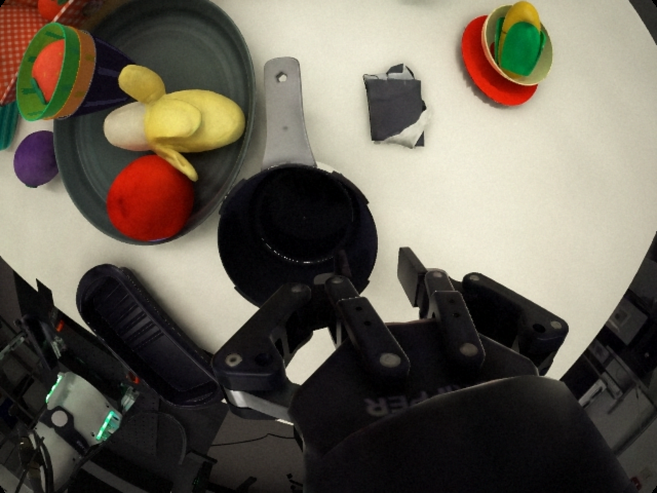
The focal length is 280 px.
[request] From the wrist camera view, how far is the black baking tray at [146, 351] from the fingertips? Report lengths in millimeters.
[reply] 372 millimeters in a straight line.
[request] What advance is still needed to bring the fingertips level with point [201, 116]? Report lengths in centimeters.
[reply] Around 4.4 centimeters forward.
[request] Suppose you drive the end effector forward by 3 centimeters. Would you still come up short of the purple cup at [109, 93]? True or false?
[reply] True.
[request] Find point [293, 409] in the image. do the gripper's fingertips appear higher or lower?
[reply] In the image, the gripper's fingertips appear higher than point [293, 409].
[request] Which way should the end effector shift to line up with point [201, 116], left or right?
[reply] Left for point [201, 116].
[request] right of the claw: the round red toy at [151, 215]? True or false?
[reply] False.
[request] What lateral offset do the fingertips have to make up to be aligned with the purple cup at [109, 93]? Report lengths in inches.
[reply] About 8.3 inches to the left.
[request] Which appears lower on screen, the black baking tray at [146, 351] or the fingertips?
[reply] In the picture, the black baking tray at [146, 351] appears lower than the fingertips.
